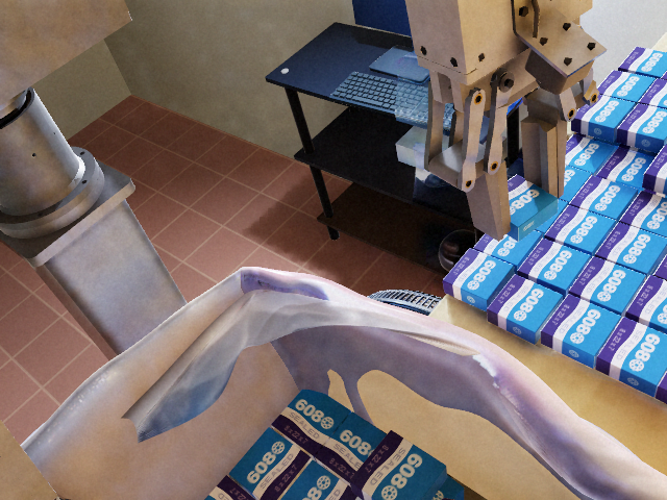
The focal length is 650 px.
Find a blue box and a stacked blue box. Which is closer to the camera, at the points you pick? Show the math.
Blue box: pixel (539, 204), depth ≈ 41.3 cm
Stacked blue box: pixel (639, 83), depth ≈ 52.5 cm
Compare the depths: 41.3 < 52.5
Closer: blue box
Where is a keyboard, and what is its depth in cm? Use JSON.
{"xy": [415, 108], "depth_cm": 180.4}
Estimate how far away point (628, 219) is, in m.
0.452
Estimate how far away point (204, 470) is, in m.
0.368
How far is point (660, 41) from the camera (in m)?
0.607
